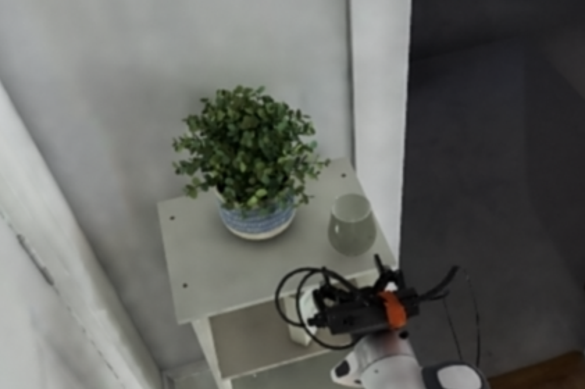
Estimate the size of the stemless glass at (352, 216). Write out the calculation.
Actual span ≈ 11.3 cm
Edges: (352, 193), (352, 257)
Span in pixels = 257 - 193 = 64 px
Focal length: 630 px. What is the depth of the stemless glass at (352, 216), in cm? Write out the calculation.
Depth = focal length × actual span / span in pixels = 630 × 11.3 / 64 = 111.2 cm
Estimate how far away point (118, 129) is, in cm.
117.0
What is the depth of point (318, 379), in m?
1.588
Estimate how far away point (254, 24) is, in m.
1.094
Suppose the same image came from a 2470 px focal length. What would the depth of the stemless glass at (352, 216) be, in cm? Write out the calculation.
Depth = focal length × actual span / span in pixels = 2470 × 11.3 / 64 = 436.1 cm
